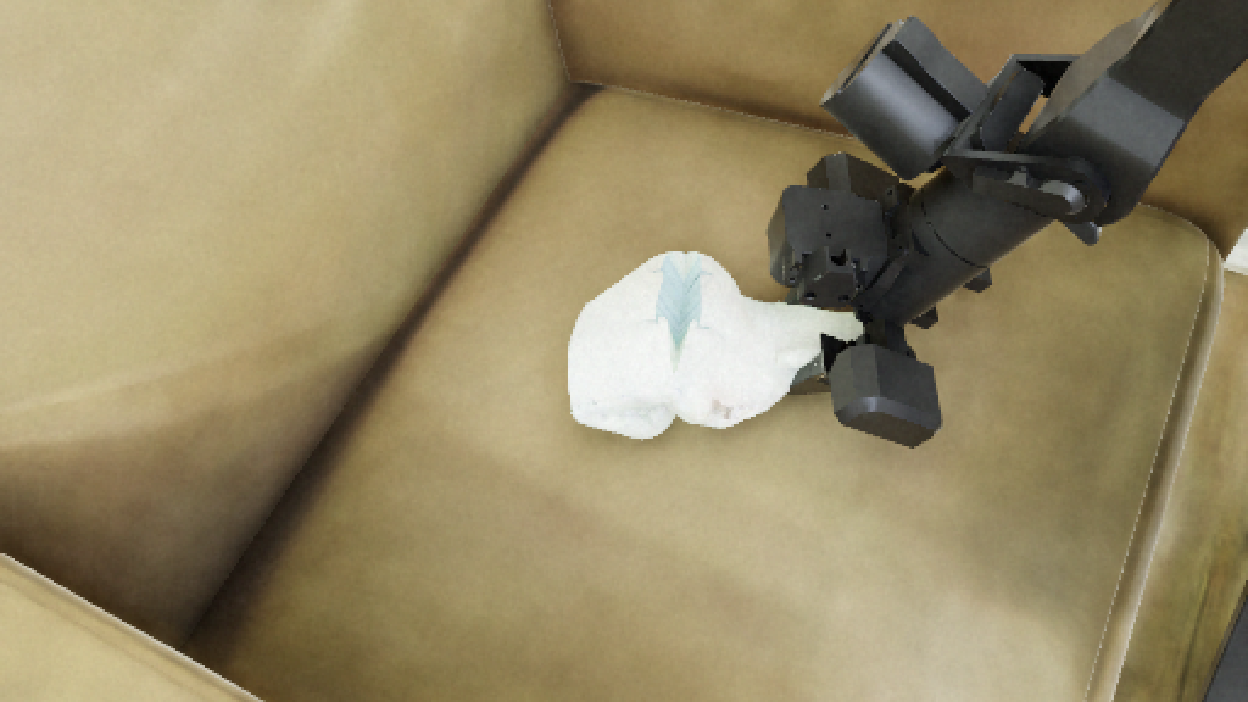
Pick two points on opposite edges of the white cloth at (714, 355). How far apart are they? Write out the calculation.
Actual span ≈ 10.8 cm
Opposite edges: (700, 253), (724, 426)
Span in the image = √((724 − 700)² + (426 − 253)²) = 175 px
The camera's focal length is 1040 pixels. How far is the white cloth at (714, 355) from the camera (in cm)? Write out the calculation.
Depth = focal length × actual span ÷ span in the image = 1040 × 10.8 ÷ 175 = 64.2 cm
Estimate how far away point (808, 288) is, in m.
0.542
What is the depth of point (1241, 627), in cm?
92.3
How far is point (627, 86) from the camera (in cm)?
90.0
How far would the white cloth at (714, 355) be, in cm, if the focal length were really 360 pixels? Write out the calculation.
Depth = focal length × actual span ÷ span in the image = 360 × 10.8 ÷ 175 = 22.2 cm
